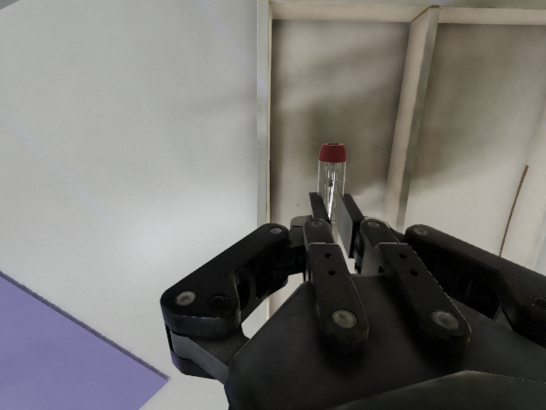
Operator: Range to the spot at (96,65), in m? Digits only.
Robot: 0.167
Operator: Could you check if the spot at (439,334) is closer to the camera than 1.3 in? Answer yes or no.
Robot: No
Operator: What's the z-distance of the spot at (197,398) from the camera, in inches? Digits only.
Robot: 10.2
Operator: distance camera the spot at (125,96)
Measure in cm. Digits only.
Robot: 17.3
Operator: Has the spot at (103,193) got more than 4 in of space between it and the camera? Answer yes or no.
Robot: Yes
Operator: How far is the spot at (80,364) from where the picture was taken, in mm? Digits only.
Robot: 246
